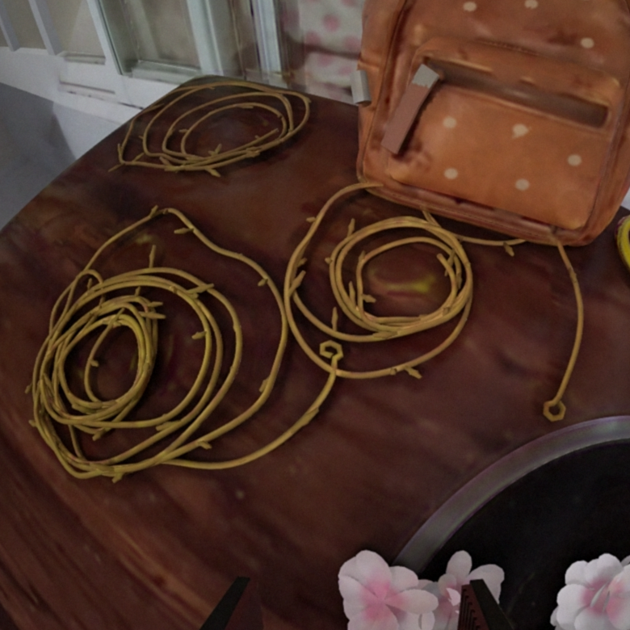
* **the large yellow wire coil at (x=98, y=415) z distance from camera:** 198 millimetres
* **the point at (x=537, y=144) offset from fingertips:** right by 96 millimetres, up by 198 millimetres and forward by 79 millimetres
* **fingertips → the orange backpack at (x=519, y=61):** 258 millimetres
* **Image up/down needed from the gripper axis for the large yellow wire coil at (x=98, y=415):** up
